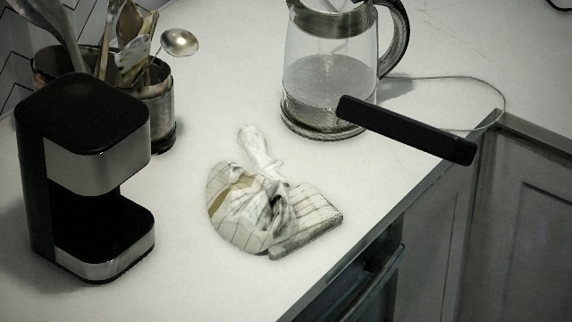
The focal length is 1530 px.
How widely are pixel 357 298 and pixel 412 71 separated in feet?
1.602

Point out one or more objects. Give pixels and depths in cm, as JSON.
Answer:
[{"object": "folded towel", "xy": [325, 214], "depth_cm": 232.6}, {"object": "checked dish towel", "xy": [246, 212], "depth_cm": 228.4}, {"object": "coffee machine", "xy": [79, 171], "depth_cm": 208.1}, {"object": "kitchen utensil", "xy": [58, 11], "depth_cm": 236.9}, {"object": "crumpled white cloth", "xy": [250, 142], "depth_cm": 245.7}]

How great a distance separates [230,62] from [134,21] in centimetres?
29.7

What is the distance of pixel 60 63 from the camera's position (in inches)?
96.96

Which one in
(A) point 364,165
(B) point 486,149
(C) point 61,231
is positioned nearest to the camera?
(C) point 61,231

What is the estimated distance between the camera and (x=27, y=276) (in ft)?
7.318

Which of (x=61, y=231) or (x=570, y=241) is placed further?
(x=570, y=241)

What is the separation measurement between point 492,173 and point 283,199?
1.672 feet

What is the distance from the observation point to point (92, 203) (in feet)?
7.511

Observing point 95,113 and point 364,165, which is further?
point 364,165

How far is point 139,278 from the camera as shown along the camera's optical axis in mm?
2232

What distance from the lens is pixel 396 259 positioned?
2.412 metres

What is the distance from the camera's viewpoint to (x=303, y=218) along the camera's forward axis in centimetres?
231.7

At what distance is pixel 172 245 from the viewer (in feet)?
7.507

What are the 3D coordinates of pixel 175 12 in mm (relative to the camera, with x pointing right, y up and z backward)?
(-200, 268, -2768)

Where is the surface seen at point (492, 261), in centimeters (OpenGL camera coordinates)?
(37.6, -18.3, -278.2)

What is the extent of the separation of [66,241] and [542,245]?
2.971 feet

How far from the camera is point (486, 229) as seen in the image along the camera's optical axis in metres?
2.747
